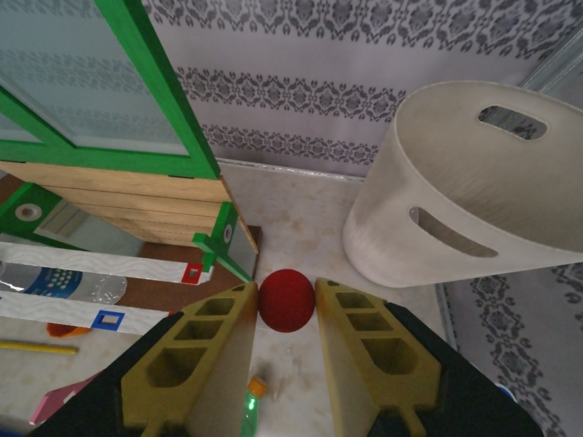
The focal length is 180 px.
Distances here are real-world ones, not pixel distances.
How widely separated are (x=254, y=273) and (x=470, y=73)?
1.849 feet

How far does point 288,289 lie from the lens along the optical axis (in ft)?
0.293

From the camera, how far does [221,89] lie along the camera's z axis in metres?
0.419

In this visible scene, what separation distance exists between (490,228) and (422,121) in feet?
0.785

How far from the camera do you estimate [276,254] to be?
1.442ft

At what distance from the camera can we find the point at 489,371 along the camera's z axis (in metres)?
0.322

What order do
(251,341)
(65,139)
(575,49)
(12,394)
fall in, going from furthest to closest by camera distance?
(12,394), (575,49), (65,139), (251,341)

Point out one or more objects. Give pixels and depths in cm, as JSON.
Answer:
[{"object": "green-framed box", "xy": [166, 271], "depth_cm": 19.2}, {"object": "rod", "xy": [73, 350], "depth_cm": 34.0}, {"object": "white bin", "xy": [517, 183], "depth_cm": 29.2}]

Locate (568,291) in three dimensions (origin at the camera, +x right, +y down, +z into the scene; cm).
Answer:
(37.6, 9.9, 24.5)

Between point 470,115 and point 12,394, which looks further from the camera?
point 12,394

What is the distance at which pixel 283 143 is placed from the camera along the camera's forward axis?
0.521m

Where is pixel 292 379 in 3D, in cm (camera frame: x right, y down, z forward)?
(0.3, 29.4, 32.9)

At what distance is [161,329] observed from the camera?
0.054 meters

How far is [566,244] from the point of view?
8.27 inches

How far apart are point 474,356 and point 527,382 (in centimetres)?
8.4

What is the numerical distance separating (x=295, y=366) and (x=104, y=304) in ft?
1.034

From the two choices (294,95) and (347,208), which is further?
(347,208)

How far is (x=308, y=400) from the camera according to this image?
1.036 ft
